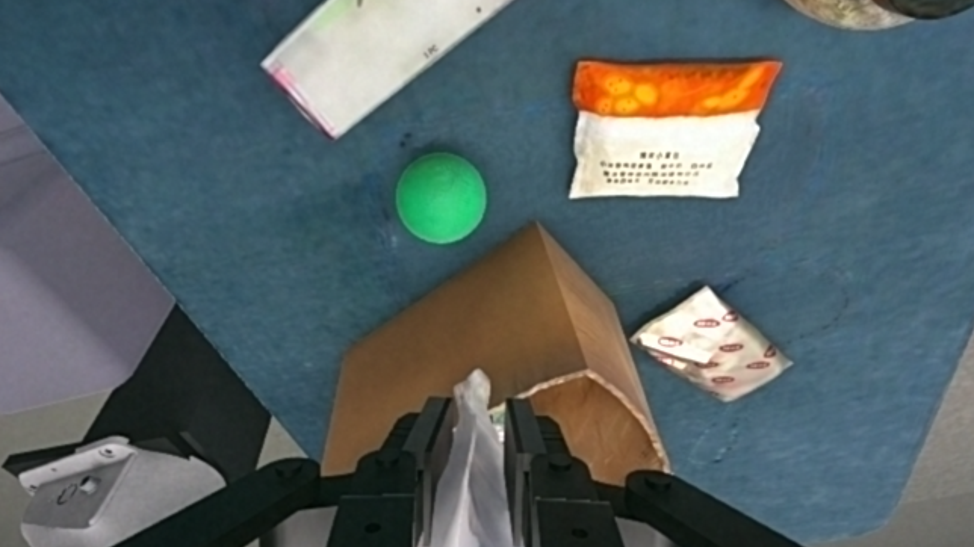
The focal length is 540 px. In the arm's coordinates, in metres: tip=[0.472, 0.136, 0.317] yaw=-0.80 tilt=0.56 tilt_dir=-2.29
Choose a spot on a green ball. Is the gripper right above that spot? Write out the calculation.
Green ball: at (451, 204)
Where the gripper would land: (461, 83)
Gap right in the image ~ -0.007 m
Gap up in the image ~ -0.057 m
Image right, in the arm's axes = (cos(yaw), sin(yaw)) = (cos(-0.80), sin(-0.80)) = (0.697, -0.717)
Image up, in the arm's axes = (-sin(yaw), cos(yaw)) = (0.717, 0.697)
Move = gap right * image right + gap up * image up = -0.007 * (0.697, -0.717) + (-0.057) * (0.717, 0.697) = (-0.046, -0.035) m
New position = tip + move = (0.472, 0.136) + (-0.046, -0.035) = (0.426, 0.101) m
Length of the move = sqrt((-0.046)**2 + (-0.035)**2) = 0.058 m
Lined up (within 0.02 m)? 0.058 >= 0.02, so no
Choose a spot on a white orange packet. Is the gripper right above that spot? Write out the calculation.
White orange packet: at (673, 118)
Where the gripper would land: (461, 83)
Gap right in the image ~ 0.140 m
Gap up in the image ~ -0.013 m
Image right, in the arm's axes = (cos(yaw), sin(yaw)) = (cos(-0.80), sin(-0.80)) = (0.697, -0.717)
Image up, in the arm's axes = (-sin(yaw), cos(yaw)) = (0.717, 0.697)
Move = gap right * image right + gap up * image up = 0.140 * (0.697, -0.717) + (-0.013) * (0.717, 0.697) = (0.088, -0.109) m
New position = tip + move = (0.472, 0.136) + (0.088, -0.109) = (0.560, 0.027) m
Length of the move = sqrt(0.088**2 + (-0.109)**2) = 0.140 m
Lined up (within 0.02 m)? 0.140 >= 0.02, so no
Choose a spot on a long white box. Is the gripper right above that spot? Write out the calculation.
Long white box: at (395, 2)
Where the gripper would land: (461, 83)
Gap right in the image ~ -0.036 m
Gap up in the image ~ 0.061 m
Image right, in the arm's axes = (cos(yaw), sin(yaw)) = (cos(-0.80), sin(-0.80)) = (0.697, -0.717)
Image up, in the arm's axes = (-sin(yaw), cos(yaw)) = (0.717, 0.697)
Move = gap right * image right + gap up * image up = -0.036 * (0.697, -0.717) + 0.061 * (0.717, 0.697) = (0.019, 0.068) m
New position = tip + move = (0.472, 0.136) + (0.019, 0.068) = (0.491, 0.204) m
Length of the move = sqrt(0.019**2 + 0.068**2) = 0.071 m
Lined up (within 0.02 m)? 0.071 >= 0.02, so no
